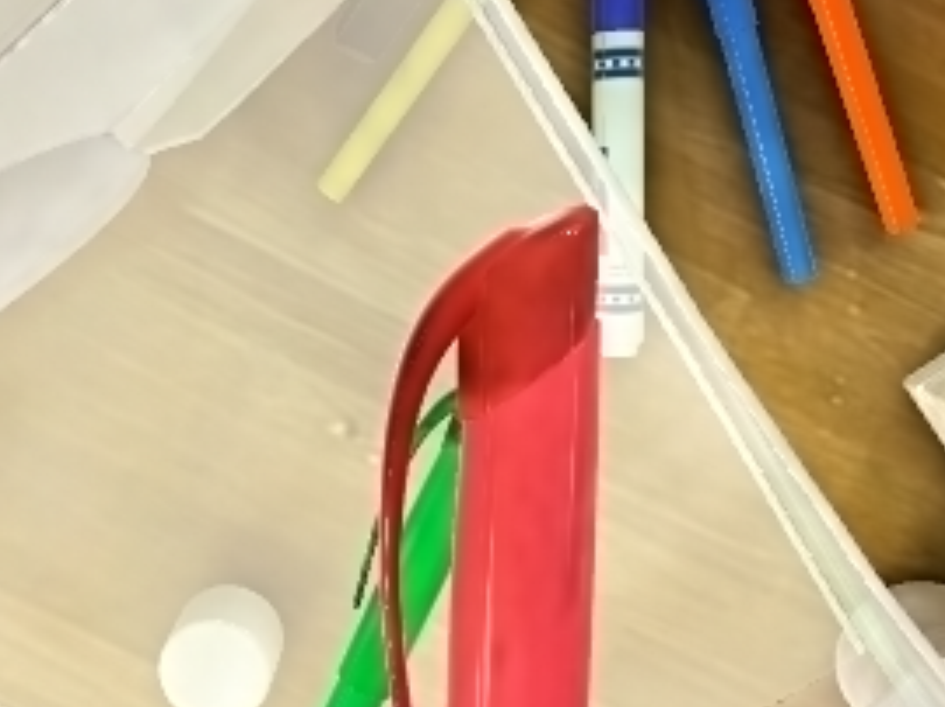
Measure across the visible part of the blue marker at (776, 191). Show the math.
Physical span ≈ 7.4 cm
Edge pixels: (737, 32), (800, 283)
Span in pixels = √((800 − 737)² + (283 − 32)²) = 259 px
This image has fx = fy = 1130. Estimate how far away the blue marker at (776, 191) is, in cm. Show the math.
Distance from the camera = focal length × physical span / span in pixels = 1130 × 7.4 / 259 = 32.3 cm
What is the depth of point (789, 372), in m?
0.340
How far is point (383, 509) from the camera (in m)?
0.086
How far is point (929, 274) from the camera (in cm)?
33.5
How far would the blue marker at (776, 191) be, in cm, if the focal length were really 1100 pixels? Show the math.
Distance from the camera = focal length × physical span / span in pixels = 1100 × 7.4 / 259 = 31.4 cm
